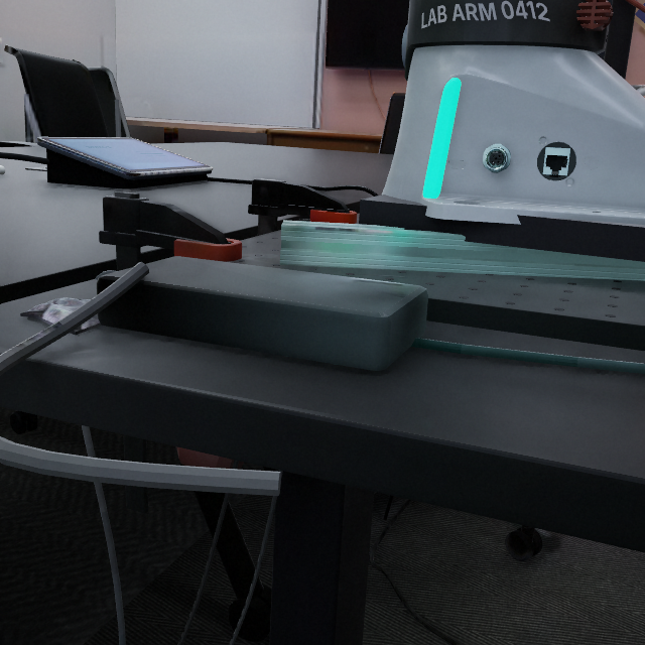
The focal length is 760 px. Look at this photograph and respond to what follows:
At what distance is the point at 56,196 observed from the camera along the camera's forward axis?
3.578 feet

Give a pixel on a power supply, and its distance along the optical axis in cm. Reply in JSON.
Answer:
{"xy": [242, 296], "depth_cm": 34.0}

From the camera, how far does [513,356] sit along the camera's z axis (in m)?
0.35

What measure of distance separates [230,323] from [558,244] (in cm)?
22.2

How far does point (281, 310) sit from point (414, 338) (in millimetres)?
69

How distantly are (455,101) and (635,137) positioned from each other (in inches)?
4.35

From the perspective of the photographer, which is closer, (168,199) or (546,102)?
(546,102)

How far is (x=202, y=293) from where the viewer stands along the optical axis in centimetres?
34.6

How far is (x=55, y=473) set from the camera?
22.0cm

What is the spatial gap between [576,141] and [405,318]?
0.677ft

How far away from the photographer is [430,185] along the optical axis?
492 mm

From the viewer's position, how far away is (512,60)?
0.47 meters

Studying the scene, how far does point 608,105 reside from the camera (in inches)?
18.17

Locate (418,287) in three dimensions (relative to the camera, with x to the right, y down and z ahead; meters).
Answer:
(0.047, -0.017, 0.371)

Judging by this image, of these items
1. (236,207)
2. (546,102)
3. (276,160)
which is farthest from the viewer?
(276,160)

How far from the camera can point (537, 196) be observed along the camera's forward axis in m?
0.48

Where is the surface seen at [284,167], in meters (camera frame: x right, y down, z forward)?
(-0.095, -0.389, 1.914)

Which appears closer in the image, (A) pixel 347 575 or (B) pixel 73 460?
(B) pixel 73 460

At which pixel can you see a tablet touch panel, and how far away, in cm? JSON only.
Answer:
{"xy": [146, 168], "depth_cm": 125.3}
